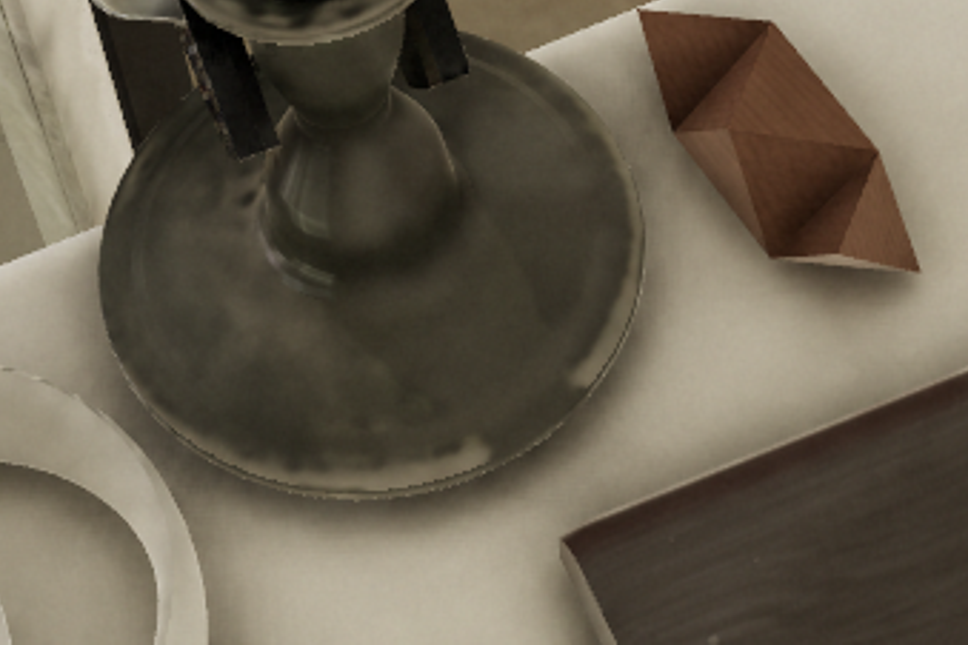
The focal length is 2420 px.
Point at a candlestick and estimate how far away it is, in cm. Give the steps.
Location: (272, 286)
Opposite edges: (159, 122), (645, 223)
Size in the image = √((645 − 159)² + (223 − 122)²) = 496 px
Actual size ≈ 9.0 cm
Distance = focal length × actual size ÷ size in the image = 2420 × 9.0 ÷ 496 = 43.9 cm
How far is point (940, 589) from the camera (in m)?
0.382
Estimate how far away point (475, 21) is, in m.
2.007
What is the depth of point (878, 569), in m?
0.381
